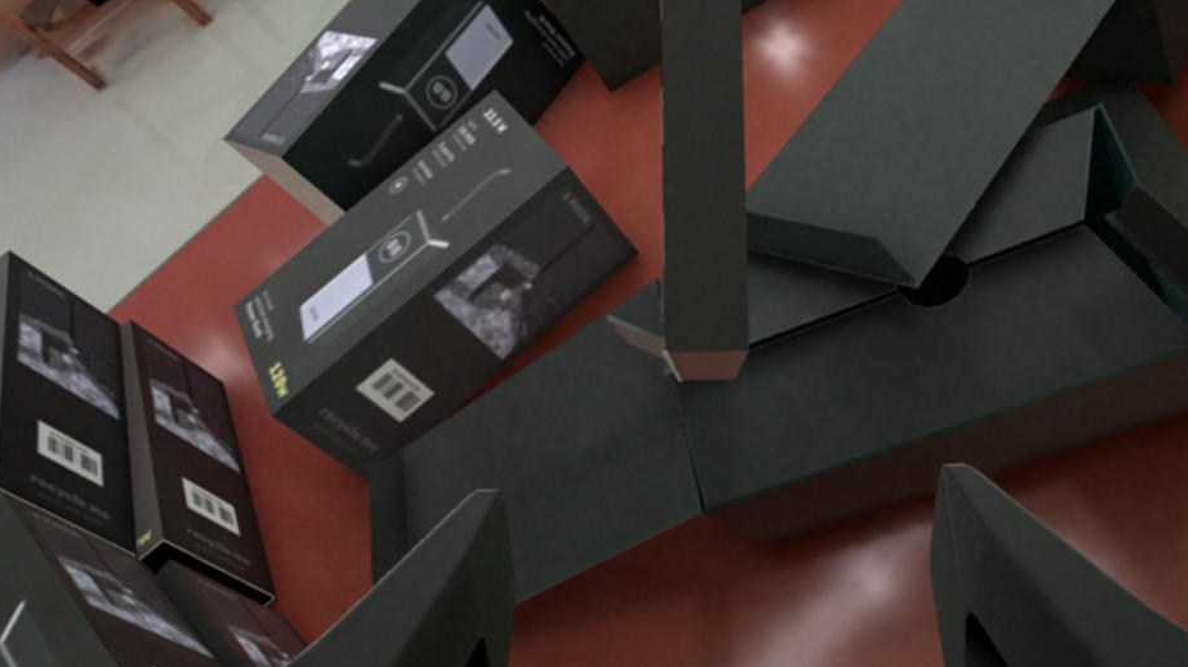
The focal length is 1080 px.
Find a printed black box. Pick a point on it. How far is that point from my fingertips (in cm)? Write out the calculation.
Where the fingertips would meet: pixel (720, 525), depth ≈ 11.3 cm
Printed black box: pixel (343, 380), depth ≈ 50.5 cm
Ahead = object depth − fingertip depth = 50.5 − 11.3 = 39.2 cm
Right of the fingertips ≈ -17.9 cm
Down from the fingertips ≈ 2.7 cm
Total distance = √(ahead² + right² + down²) = √(39.2² + (-17.9)² + 2.7²) = 43.2 cm
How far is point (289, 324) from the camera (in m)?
0.532
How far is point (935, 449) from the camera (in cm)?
36.2
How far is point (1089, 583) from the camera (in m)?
0.081
